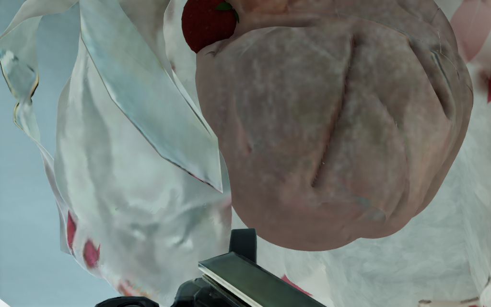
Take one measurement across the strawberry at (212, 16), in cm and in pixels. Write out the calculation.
Real size: about 3.4 cm
Opposite edges: (182, 31), (232, 7)
Size in pixels = sqrt((232 - 182)^2 + (31 - 7)^2) = 55 px
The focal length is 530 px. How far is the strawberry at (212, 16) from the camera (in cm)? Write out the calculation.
Distance from the camera = focal length * real size / size in pixels = 530 * 3.4 / 55 = 32.8 cm
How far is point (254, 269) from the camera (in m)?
0.106
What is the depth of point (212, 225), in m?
0.220
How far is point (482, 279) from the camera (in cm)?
43.9
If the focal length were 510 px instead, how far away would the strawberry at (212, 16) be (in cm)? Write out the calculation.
Distance from the camera = focal length * real size / size in pixels = 510 * 3.4 / 55 = 31.5 cm
